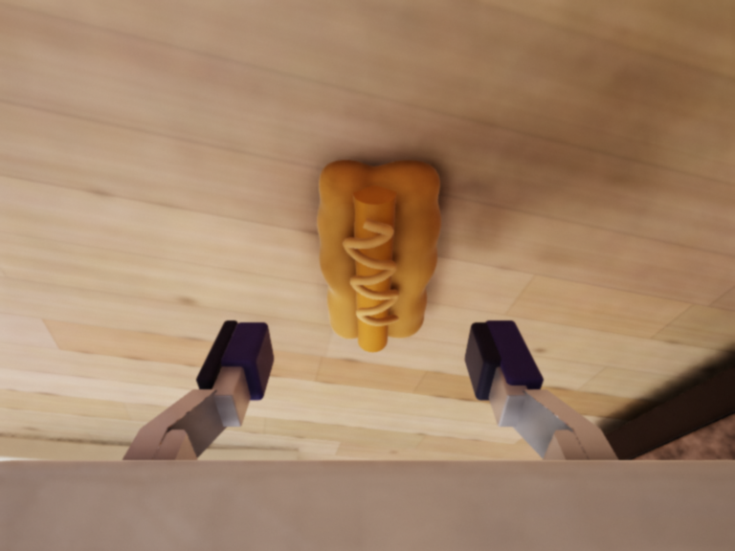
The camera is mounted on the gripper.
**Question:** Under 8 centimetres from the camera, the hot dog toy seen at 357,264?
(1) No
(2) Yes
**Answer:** 1

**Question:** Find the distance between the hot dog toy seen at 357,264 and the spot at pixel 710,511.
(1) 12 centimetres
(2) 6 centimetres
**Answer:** 1

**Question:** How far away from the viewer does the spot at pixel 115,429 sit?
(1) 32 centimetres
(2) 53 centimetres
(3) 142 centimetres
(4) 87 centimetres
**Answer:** 1

